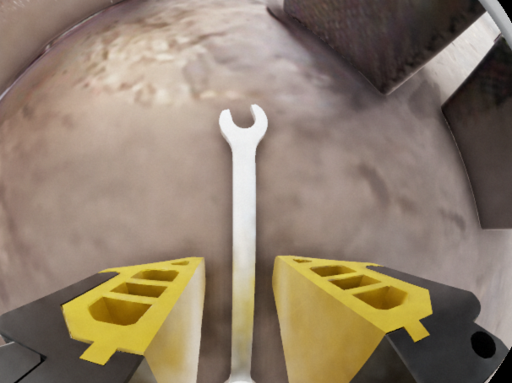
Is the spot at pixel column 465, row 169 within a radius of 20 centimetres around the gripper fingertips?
Yes
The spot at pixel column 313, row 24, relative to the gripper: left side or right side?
Right
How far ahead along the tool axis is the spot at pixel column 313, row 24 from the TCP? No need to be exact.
Approx. 6 centimetres
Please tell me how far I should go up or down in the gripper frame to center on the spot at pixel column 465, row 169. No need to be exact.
Up: 4 centimetres
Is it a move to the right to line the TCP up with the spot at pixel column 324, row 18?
Yes
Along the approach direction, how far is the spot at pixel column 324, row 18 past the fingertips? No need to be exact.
Approx. 5 centimetres
